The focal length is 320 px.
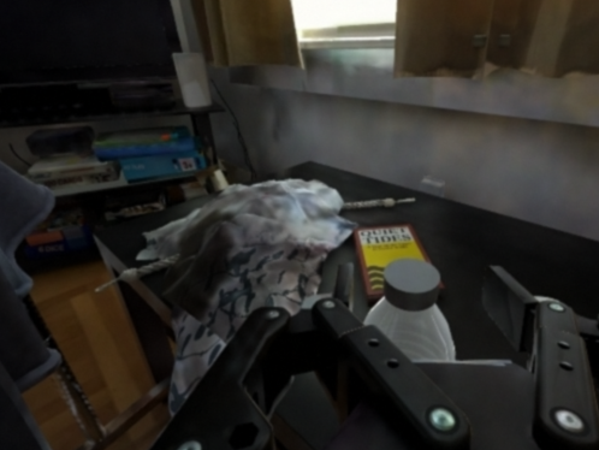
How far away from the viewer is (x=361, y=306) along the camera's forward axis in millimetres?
426

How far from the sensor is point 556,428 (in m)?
0.06

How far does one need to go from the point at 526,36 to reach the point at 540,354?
689 mm

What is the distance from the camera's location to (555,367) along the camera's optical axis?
0.230 ft

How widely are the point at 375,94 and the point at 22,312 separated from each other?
0.94 meters

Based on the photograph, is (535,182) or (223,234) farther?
(535,182)

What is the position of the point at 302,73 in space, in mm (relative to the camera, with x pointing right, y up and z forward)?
(30, 553, 1165)

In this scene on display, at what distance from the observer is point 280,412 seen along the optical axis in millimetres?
322

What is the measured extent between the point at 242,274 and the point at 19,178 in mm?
233

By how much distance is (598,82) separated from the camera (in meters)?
0.50

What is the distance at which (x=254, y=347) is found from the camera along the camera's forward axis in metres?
0.10

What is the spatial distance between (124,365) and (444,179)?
3.362 feet

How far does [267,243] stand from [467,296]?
29.5cm

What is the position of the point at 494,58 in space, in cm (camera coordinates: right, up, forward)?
(41.9, 35.5, 59.7)

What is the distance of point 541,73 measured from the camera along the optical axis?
1.554 feet

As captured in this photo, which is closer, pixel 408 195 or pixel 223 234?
pixel 223 234

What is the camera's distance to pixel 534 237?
1.684 feet

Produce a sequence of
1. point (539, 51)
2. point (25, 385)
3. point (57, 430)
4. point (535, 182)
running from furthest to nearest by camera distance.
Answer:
point (57, 430) > point (535, 182) > point (539, 51) > point (25, 385)

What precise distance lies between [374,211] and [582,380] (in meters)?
0.61

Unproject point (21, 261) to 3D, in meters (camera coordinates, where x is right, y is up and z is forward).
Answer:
(-1.016, -0.129, 1.481)

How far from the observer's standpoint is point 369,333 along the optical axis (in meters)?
0.09

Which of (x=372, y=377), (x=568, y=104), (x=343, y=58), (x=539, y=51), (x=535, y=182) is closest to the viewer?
(x=372, y=377)

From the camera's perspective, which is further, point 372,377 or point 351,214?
point 351,214
